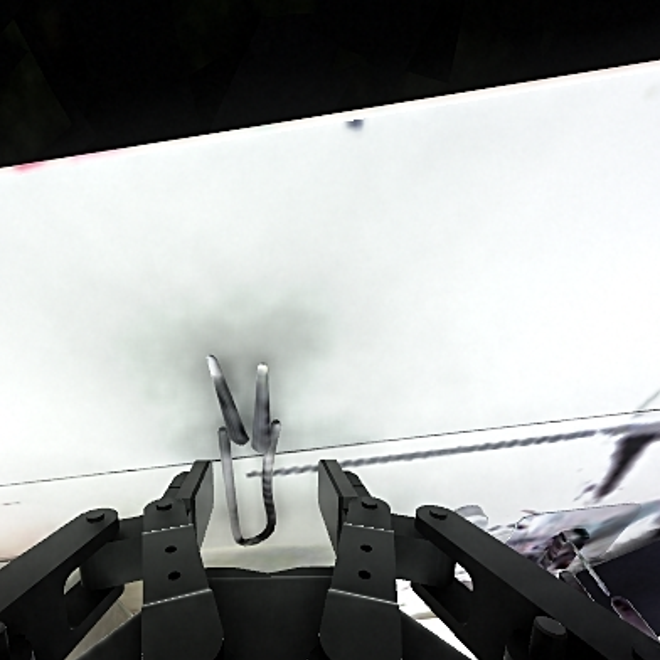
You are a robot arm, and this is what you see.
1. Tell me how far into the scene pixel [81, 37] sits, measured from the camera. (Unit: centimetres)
about 33.9 centimetres
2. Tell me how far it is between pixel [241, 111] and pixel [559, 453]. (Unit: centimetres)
about 37.8 centimetres
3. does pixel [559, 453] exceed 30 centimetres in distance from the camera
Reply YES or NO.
NO
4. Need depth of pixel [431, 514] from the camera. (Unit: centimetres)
about 9.9 centimetres
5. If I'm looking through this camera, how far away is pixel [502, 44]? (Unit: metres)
about 0.402 metres
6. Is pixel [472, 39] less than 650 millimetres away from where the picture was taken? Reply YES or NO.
YES
